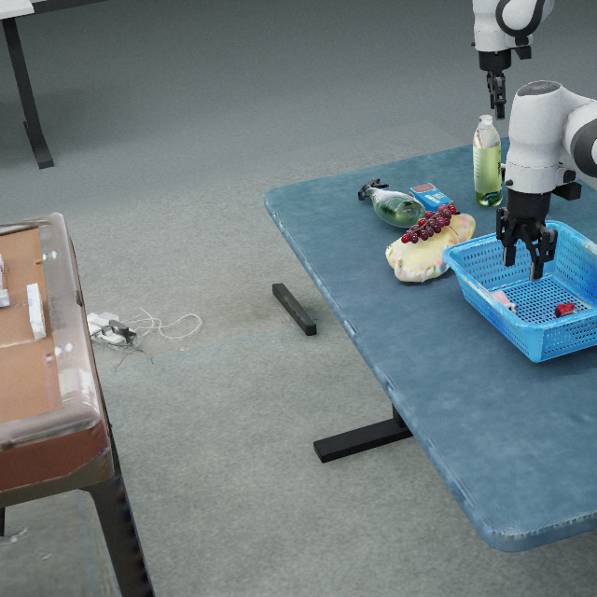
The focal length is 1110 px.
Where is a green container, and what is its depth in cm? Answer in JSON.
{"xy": [408, 209], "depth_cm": 239.3}
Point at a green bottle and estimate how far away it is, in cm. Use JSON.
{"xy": [491, 141], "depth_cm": 243.1}
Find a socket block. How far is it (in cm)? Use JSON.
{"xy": [117, 335], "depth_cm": 359.5}
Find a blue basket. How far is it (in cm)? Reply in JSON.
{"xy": [450, 255], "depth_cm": 211.6}
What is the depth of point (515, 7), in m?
2.382
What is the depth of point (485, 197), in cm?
249.5
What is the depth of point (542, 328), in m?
1.842
